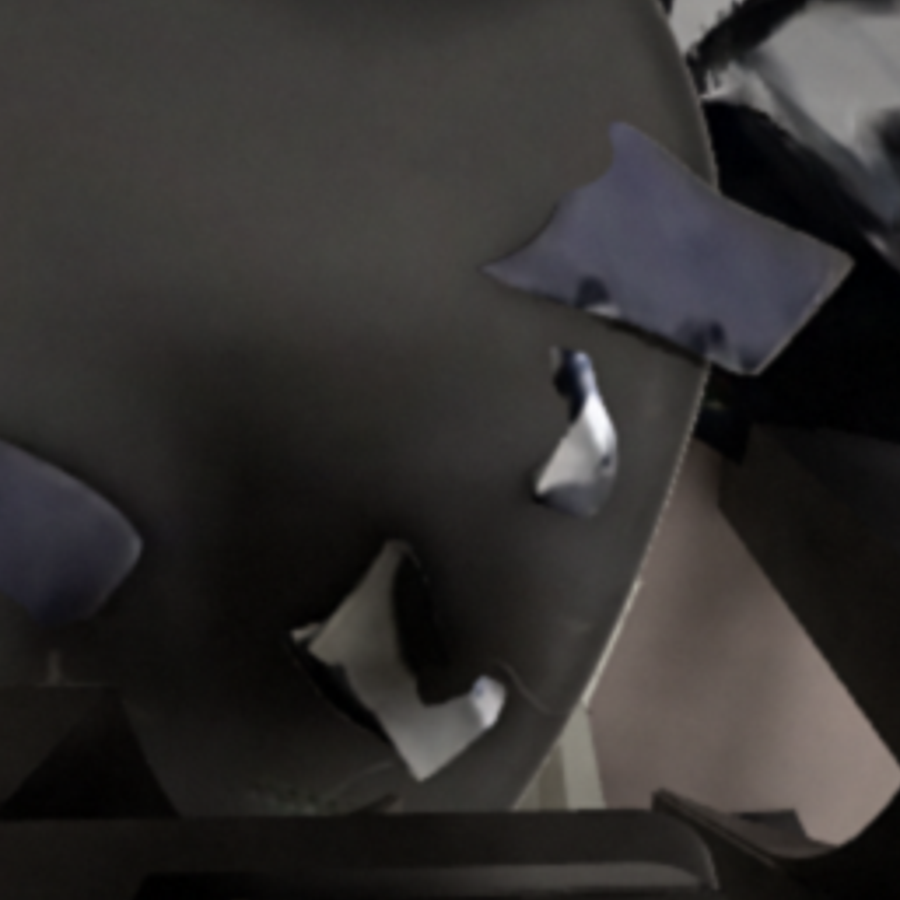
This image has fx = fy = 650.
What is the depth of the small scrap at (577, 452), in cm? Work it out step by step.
True size ~ 4.9 cm
Endpoints: (569, 514), (590, 360)
Size in the image = sqrt((590 - 569)**2 + (514 - 360)**2) = 155 px
Distance = focal length * true size / size in the image = 650 * 4.9 / 155 = 20.5 cm
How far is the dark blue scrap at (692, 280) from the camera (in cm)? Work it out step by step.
True size ~ 7.9 cm
Endpoints: (557, 200), (790, 338)
Size in the image = sqrt((790 - 557)**2 + (338 - 200)**2) = 271 px
Distance = focal length * true size / size in the image = 650 * 7.9 / 271 = 18.9 cm
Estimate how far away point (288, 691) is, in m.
0.231
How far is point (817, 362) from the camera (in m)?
0.571
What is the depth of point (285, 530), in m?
0.216
